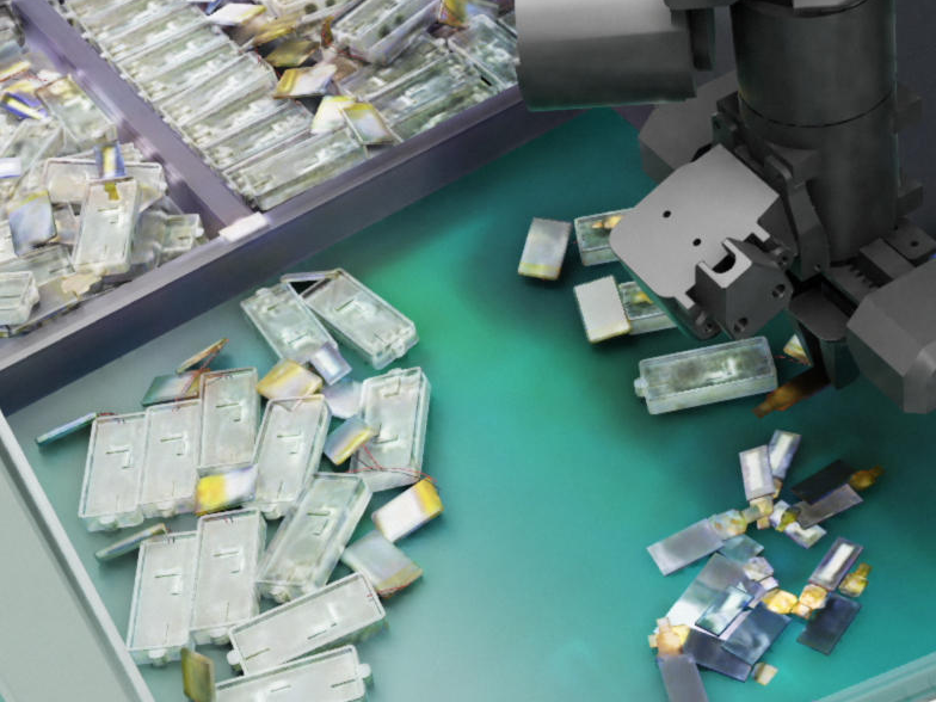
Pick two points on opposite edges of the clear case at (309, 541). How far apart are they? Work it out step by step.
Physical size ≈ 6.5 cm
Edge pixels: (276, 601), (348, 472)
Size in the image = sqrt((348 - 276)^2 + (601 - 472)^2) = 148 px
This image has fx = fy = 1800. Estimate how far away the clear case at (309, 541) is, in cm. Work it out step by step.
Distance from the camera = focal length * physical size / size in the image = 1800 * 6.5 / 148 = 79.1 cm
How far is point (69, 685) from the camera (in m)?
0.495
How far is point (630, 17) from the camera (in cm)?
60.7
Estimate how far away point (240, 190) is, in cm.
90.5
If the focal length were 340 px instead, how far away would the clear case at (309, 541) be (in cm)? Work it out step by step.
Distance from the camera = focal length * physical size / size in the image = 340 * 6.5 / 148 = 14.9 cm
